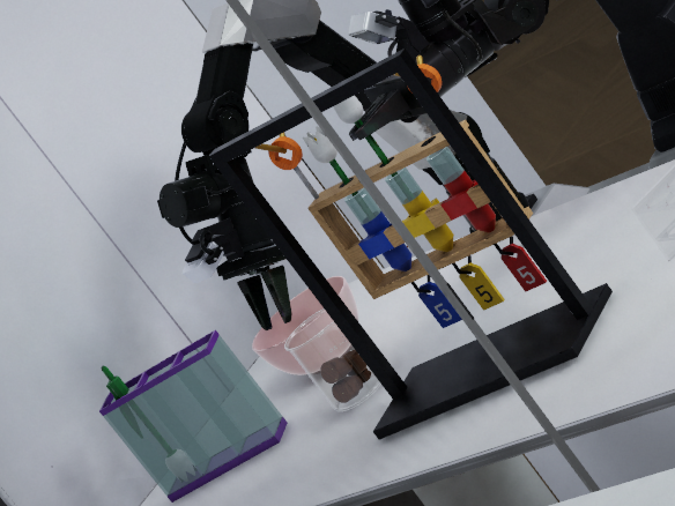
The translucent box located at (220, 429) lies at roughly 3.21 meters from the camera.
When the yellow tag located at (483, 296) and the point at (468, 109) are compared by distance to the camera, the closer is the yellow tag located at (483, 296).
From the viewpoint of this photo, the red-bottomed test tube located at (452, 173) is 2.90 meters away.
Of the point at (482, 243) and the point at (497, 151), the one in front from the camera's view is the point at (482, 243).
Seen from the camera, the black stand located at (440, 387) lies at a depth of 2.96 meters.
